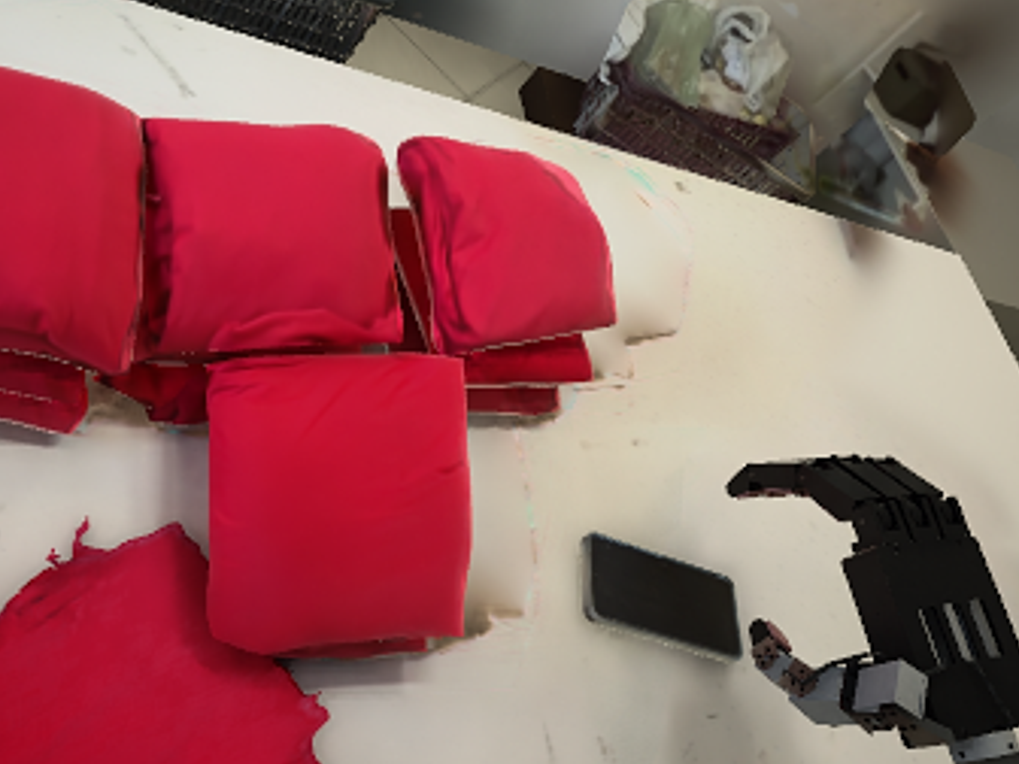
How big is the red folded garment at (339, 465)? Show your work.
True span ≈ 19.6 cm
Edge pixels: (339, 355), (339, 642)
Span in pixels = 642 - 355 = 287 px
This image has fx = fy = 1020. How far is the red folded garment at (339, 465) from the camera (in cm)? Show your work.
Depth = focal length · true span / span in pixels = 1020 · 19.6 / 287 = 69.7 cm
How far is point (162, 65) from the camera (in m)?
0.981
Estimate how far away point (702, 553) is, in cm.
99.3
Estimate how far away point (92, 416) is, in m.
0.744
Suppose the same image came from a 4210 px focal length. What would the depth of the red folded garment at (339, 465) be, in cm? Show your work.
Depth = focal length · true span / span in pixels = 4210 · 19.6 / 287 = 287.5 cm
